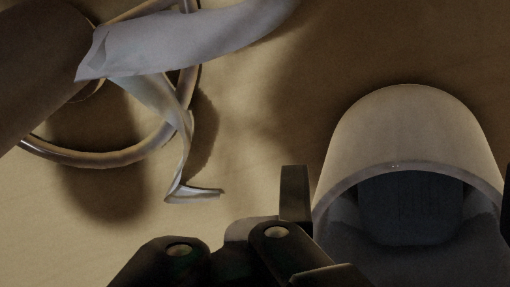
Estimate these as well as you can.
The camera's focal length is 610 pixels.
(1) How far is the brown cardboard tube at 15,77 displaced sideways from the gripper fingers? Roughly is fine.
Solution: left: 13cm
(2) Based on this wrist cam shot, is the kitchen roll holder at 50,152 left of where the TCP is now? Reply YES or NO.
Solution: YES
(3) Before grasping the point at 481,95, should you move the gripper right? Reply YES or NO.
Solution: YES
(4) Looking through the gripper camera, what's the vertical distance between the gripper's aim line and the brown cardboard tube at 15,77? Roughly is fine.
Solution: up: 2cm
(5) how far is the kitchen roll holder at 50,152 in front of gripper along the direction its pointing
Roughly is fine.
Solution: 13cm
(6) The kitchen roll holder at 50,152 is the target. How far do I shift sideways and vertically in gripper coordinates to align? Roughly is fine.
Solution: left: 15cm, down: 4cm
